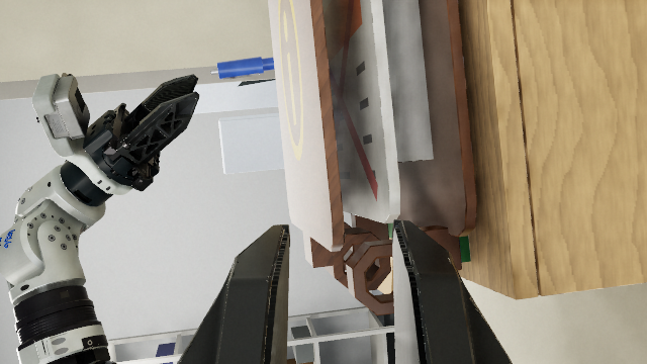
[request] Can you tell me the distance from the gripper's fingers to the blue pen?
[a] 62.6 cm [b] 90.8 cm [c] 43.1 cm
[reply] [c]
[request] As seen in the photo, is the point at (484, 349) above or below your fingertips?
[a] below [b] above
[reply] [a]
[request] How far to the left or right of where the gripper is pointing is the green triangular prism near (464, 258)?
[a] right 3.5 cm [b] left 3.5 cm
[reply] [a]
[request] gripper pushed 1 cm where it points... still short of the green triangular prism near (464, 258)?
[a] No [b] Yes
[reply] [b]
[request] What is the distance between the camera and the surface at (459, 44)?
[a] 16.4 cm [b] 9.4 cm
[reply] [a]
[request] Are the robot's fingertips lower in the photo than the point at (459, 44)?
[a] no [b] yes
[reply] [b]
